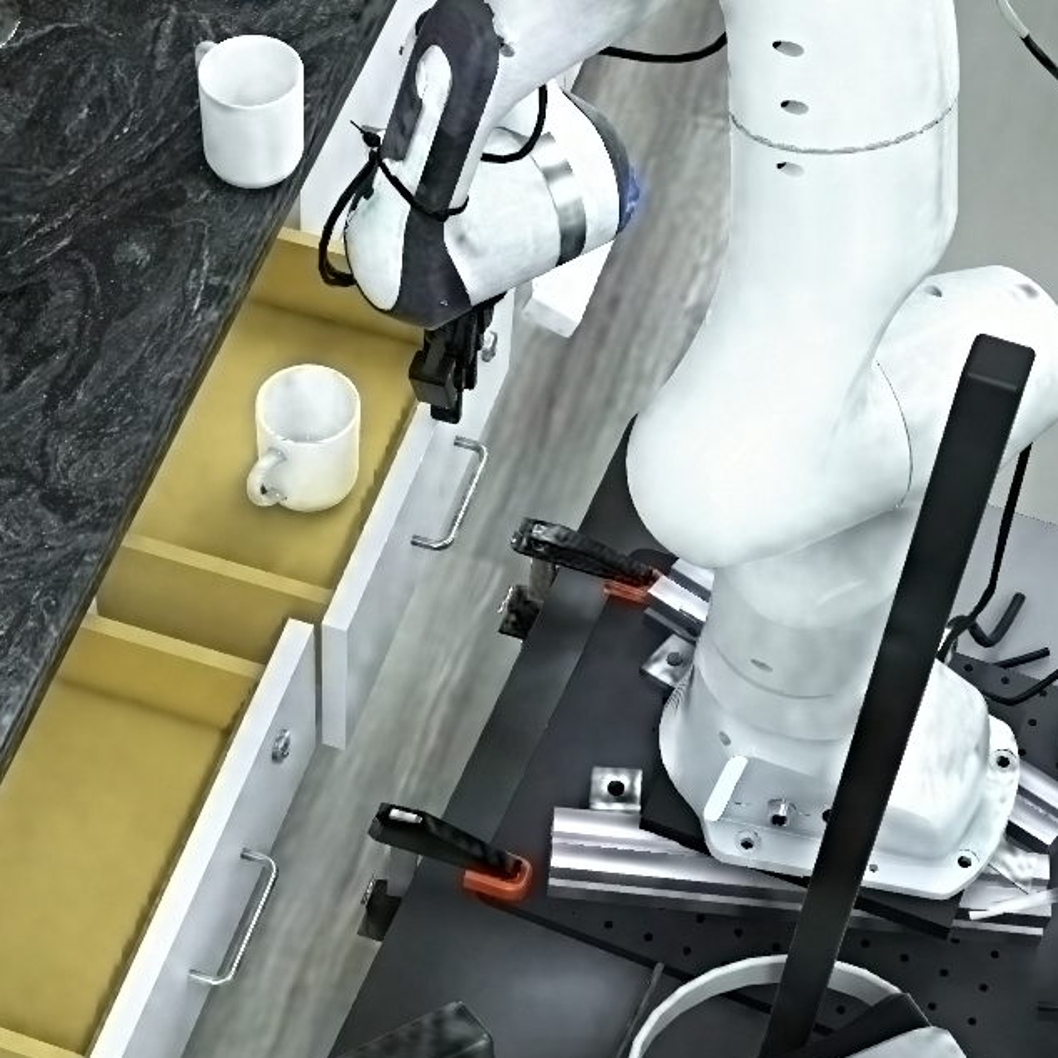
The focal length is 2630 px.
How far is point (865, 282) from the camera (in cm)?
130.2
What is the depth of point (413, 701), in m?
2.783
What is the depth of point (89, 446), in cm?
187.8
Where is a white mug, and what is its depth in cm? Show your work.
Pixel: (267, 125)
Endpoints: (246, 35), (261, 186)
Span in the image = √((261 - 246)² + (186 - 35)²) = 152 px
Actual span ≈ 11.3 cm
Distance from the camera = focal length × actual span / span in the image = 2630 × 11.3 / 152 = 195.5 cm
